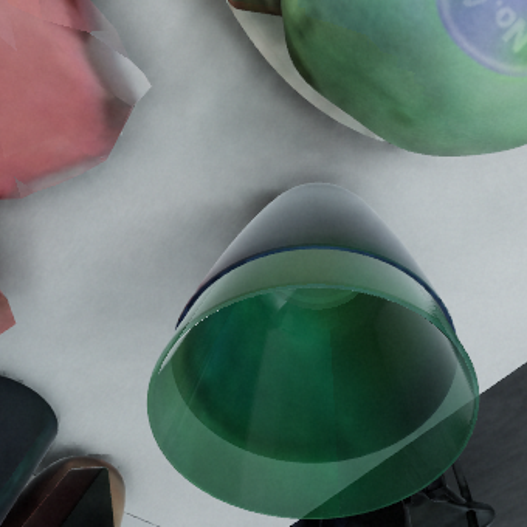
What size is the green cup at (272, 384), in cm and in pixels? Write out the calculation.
Real span: about 7.7 cm
Opposite edges: (148, 384), (478, 384)
Span in pixels = 478 - 148 = 330 px
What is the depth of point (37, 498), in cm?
21.9
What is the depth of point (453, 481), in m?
1.684
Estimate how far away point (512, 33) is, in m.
0.076
